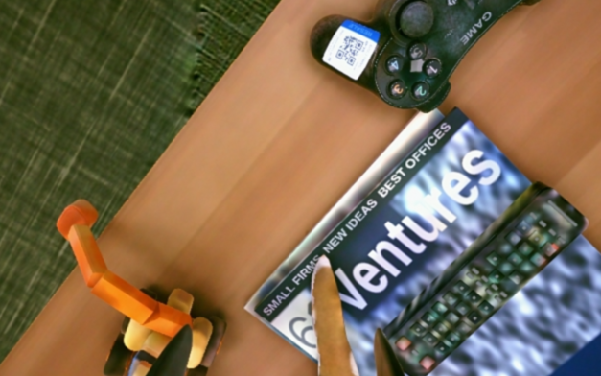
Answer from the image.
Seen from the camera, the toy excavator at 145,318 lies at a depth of 0.316 meters.
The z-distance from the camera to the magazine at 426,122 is 0.341 meters.
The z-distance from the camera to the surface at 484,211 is 0.351 meters.
